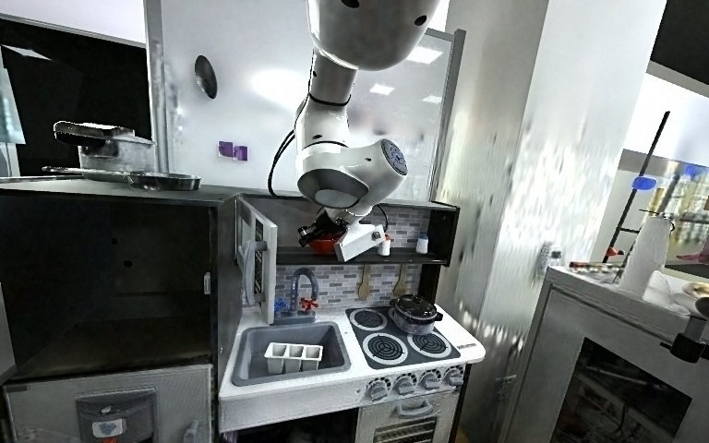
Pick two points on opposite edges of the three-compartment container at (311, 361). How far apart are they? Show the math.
Real size ≈ 12.5 cm
Opposite edges: (265, 357), (318, 360)
Size in the image = sqrt((318 - 265)^2 + (360 - 357)^2) = 53 px
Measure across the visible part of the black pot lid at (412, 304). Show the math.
Real size ≈ 12.0 cm
Opposite edges: (396, 299), (436, 312)
Size in the image = sqrt((436 - 396)^2 + (312 - 299)^2) = 42 px
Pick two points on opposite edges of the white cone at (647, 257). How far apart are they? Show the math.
Real size ≈ 20.3 cm
Opposite edges: (629, 292), (669, 218)
Size in the image = sqrt((669 - 629)^2 + (292 - 218)^2) = 84 px
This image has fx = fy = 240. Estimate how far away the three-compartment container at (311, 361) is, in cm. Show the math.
Depth = focal length * real size / size in the image = 240 * 12.5 / 53 = 56.6 cm
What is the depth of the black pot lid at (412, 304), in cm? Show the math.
Depth = focal length * real size / size in the image = 240 * 12.0 / 42 = 68.6 cm
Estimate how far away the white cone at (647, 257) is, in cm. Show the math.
Depth = focal length * real size / size in the image = 240 * 20.3 / 84 = 58.0 cm
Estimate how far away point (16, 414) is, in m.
0.38
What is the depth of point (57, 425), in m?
0.40
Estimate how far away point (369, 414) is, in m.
0.59
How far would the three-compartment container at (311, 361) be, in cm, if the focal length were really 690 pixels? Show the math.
Depth = focal length * real size / size in the image = 690 * 12.5 / 53 = 162.7 cm
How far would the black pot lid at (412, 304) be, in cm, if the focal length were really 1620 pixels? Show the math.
Depth = focal length * real size / size in the image = 1620 * 12.0 / 42 = 462.9 cm
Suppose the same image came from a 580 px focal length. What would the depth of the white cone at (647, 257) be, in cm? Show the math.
Depth = focal length * real size / size in the image = 580 * 20.3 / 84 = 140.2 cm
